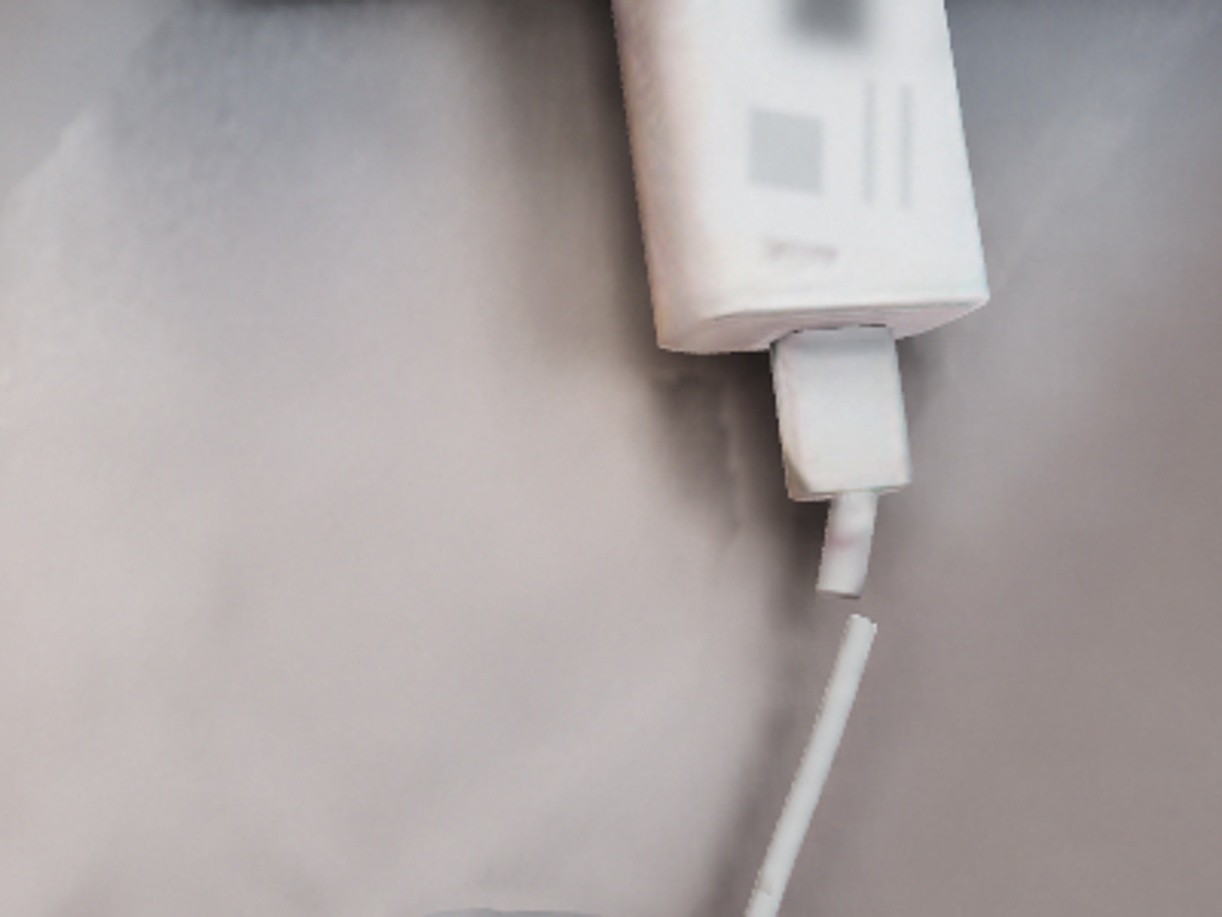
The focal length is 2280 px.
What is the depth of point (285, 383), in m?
0.267
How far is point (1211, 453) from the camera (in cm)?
31.6
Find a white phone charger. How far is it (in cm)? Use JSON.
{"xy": [859, 172], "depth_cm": 27.6}
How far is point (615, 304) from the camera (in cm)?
28.6
